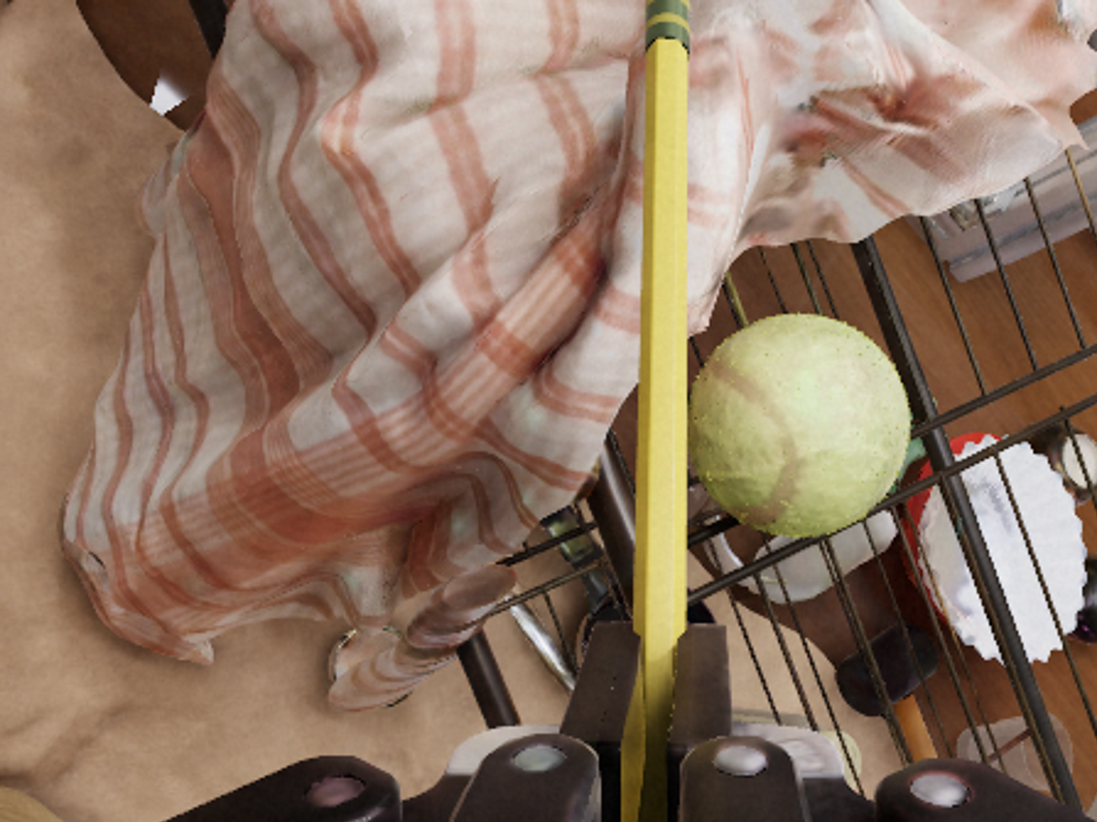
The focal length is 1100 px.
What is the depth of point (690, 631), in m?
0.146
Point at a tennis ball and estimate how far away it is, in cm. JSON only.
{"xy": [823, 403], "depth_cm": 28.7}
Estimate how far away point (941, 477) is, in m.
0.380
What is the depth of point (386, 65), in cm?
28.7
